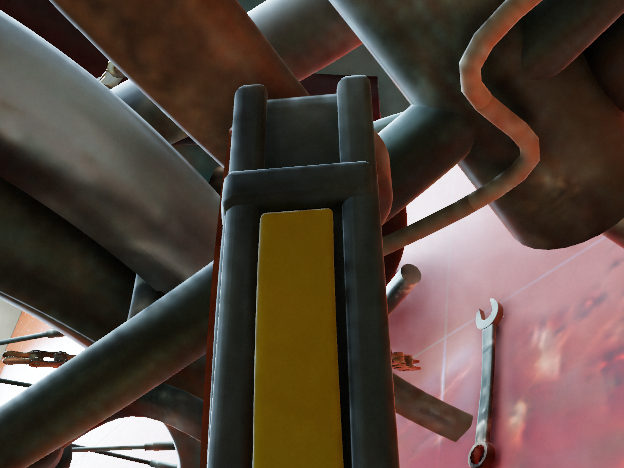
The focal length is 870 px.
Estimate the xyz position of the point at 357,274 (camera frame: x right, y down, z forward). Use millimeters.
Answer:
(4, 4, 80)

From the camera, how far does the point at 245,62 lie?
11.3 centimetres

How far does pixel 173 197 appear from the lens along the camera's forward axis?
0.820 feet

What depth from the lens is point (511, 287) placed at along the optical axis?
33.60 inches

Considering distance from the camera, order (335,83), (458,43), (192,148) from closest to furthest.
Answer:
(458,43) → (335,83) → (192,148)

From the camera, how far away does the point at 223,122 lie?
0.121 m

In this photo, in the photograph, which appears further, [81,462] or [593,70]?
[81,462]

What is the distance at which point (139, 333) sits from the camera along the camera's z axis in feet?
0.755

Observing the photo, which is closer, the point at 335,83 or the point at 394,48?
the point at 394,48

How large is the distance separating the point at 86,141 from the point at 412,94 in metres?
0.092

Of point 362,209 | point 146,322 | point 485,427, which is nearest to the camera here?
point 362,209

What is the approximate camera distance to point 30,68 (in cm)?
22.8

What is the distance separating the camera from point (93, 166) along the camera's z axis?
0.232 meters

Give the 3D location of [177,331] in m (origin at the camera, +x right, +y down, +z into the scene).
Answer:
(-0.035, 0.025, 0.225)

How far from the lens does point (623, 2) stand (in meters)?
0.170

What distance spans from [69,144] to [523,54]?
119 millimetres

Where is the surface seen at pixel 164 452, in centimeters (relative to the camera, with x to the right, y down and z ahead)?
(-25.3, 37.4, 149.3)

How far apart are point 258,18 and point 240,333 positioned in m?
0.179

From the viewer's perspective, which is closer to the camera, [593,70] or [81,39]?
[593,70]

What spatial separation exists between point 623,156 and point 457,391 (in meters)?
0.677

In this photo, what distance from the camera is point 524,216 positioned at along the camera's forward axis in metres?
0.203

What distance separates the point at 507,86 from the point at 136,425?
5.344 feet

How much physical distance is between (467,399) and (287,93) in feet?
2.440
